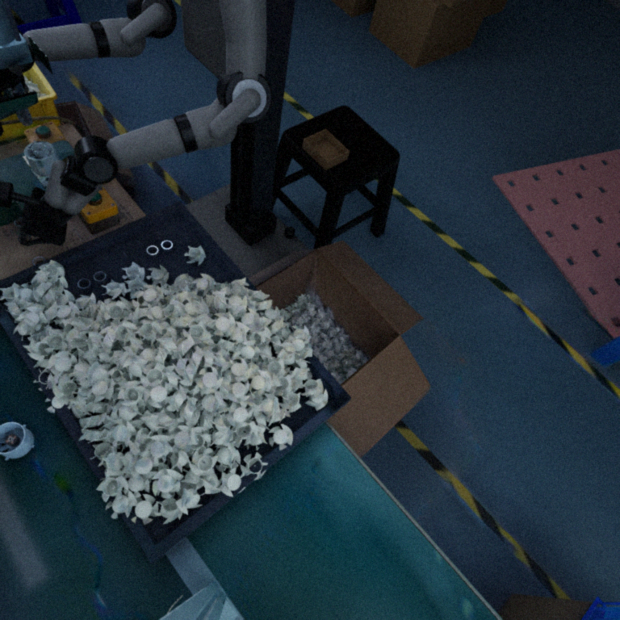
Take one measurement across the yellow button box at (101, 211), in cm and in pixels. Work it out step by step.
Actual size ≈ 8.1 cm
Endpoints: (84, 225), (114, 202)
Size in pixels = √((114 - 84)² + (225 - 202)²) = 38 px
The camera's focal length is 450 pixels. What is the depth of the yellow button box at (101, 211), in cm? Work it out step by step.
Depth = focal length · actual size / size in pixels = 450 · 8.1 / 38 = 95.9 cm
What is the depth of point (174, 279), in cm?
93.3
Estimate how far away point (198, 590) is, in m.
0.692
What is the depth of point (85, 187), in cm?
80.5
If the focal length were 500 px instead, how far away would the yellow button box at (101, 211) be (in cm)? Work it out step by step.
Depth = focal length · actual size / size in pixels = 500 · 8.1 / 38 = 106.6 cm
